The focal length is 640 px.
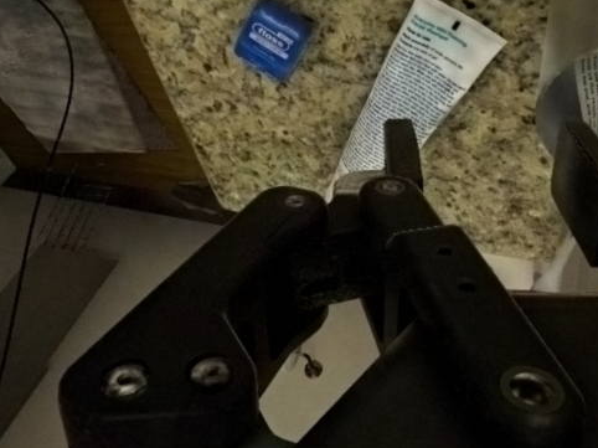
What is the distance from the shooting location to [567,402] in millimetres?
70

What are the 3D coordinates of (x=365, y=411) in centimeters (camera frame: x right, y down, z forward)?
(0.8, 2.2, 8.0)

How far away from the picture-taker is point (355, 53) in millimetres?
409

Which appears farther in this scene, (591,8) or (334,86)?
(334,86)

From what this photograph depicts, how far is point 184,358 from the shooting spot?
0.086 m

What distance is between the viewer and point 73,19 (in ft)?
5.901

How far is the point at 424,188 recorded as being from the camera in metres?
0.487

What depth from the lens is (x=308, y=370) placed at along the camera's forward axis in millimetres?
1774

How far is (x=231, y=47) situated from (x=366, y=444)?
408 millimetres

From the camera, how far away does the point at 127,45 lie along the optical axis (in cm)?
181.5

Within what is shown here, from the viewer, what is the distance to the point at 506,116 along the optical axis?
1.308 feet

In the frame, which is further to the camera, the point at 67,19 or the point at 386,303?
the point at 67,19

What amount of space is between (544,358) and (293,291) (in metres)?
0.056

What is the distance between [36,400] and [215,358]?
2040 mm

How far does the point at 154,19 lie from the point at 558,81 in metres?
0.295

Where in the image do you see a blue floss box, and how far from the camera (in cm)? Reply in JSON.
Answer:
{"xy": [264, 50], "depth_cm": 41.3}

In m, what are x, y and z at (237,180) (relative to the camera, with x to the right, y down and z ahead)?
(-0.053, -0.041, 0.579)
